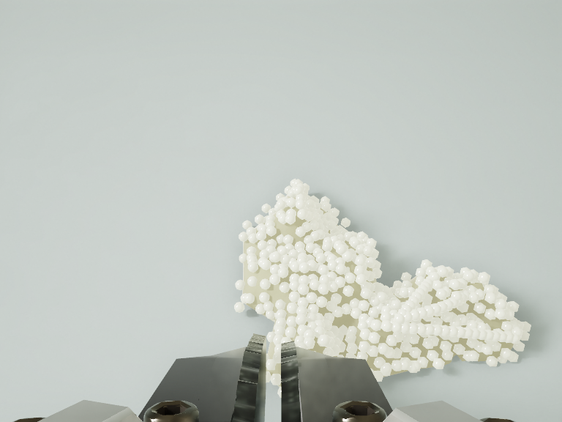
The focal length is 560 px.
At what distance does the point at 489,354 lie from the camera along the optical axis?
0.13 meters

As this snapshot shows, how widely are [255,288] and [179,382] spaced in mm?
62

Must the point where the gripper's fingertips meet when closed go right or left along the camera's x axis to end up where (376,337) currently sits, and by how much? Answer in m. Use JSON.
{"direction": "right", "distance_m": 0.023}

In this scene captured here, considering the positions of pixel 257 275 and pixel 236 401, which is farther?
pixel 257 275

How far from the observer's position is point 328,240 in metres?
0.14

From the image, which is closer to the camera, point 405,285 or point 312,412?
point 312,412

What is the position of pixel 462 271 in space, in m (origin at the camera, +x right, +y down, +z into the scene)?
(0.044, 0.015, 0.135)

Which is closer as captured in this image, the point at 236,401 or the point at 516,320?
the point at 236,401

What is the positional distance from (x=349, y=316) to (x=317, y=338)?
0.01 metres

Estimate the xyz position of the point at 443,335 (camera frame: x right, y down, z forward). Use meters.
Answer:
(0.037, 0.028, 0.127)

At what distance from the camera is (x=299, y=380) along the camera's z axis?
79mm

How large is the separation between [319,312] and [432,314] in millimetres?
26

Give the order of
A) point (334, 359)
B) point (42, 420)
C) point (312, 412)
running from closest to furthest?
point (42, 420)
point (312, 412)
point (334, 359)

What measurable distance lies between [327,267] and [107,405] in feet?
0.30

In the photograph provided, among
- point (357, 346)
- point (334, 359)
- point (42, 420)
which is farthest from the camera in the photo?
point (357, 346)

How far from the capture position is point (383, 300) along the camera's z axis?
13.3cm

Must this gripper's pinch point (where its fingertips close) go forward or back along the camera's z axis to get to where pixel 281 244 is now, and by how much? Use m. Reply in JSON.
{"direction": "forward", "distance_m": 0.019}

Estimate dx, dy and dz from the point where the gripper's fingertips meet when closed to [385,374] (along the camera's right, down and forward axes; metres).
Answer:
(0.026, 0.004, 0.003)

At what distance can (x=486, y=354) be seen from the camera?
0.438 feet

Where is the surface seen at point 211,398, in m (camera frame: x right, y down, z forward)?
(-0.009, 0.024, 0.071)

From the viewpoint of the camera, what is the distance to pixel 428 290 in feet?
0.43

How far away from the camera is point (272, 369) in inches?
5.02

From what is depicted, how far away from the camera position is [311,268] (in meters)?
0.13

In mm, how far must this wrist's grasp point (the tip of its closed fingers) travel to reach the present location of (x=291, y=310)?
12

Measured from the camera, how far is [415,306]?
128 millimetres
